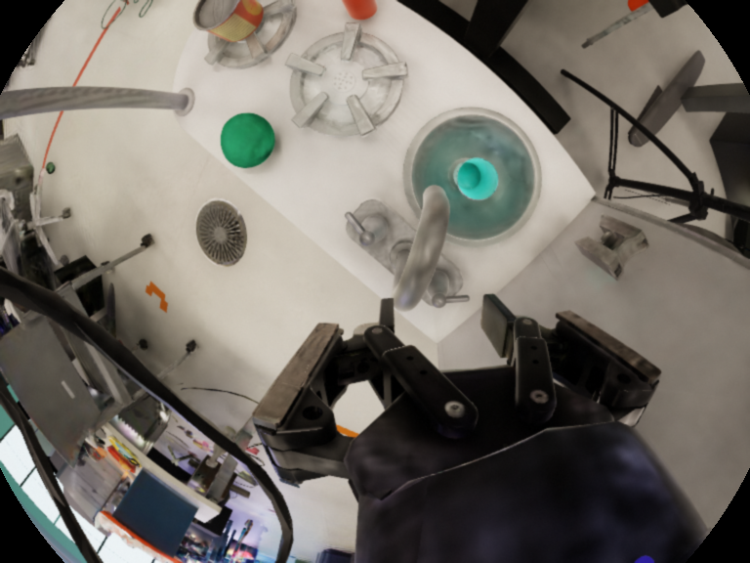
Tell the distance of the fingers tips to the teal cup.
around 26.0cm

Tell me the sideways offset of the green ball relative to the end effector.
left by 17.1cm

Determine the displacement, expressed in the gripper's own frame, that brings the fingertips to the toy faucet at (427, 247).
left by 0.6cm / up by 3.3cm / forward by 1.8cm

